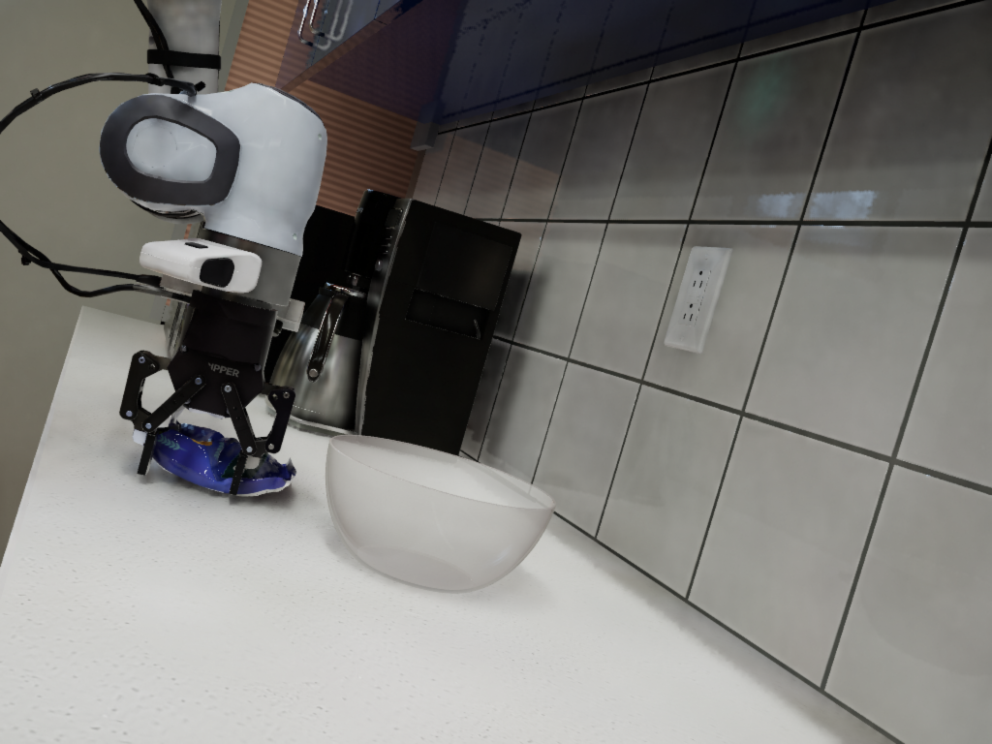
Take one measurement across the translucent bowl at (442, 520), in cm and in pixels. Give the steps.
Actual size ≈ 17.3 cm
Edges: (325, 490), (532, 549)
Apparent size = √((532 − 325)² + (549 − 490)²) = 215 px
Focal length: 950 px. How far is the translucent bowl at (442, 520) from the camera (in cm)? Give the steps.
Distance from the camera = focal length × actual size ÷ apparent size = 950 × 17.3 ÷ 215 = 76.4 cm
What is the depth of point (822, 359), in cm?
87.9
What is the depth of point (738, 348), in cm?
99.5
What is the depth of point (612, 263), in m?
1.285
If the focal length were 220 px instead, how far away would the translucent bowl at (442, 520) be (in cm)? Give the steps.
Distance from the camera = focal length × actual size ÷ apparent size = 220 × 17.3 ÷ 215 = 17.7 cm
